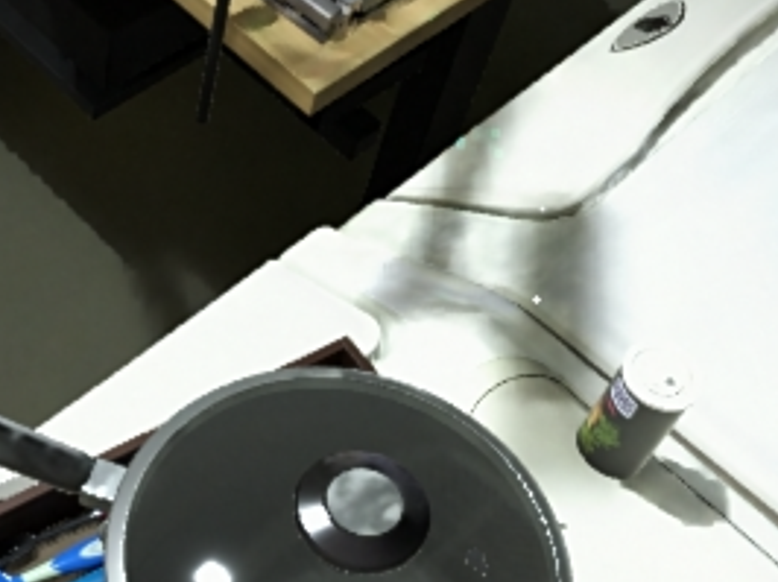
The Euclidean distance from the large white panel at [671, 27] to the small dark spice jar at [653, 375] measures 48.2 cm.
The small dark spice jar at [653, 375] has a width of 4.0 cm.
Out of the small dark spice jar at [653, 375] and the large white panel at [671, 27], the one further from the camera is the large white panel.
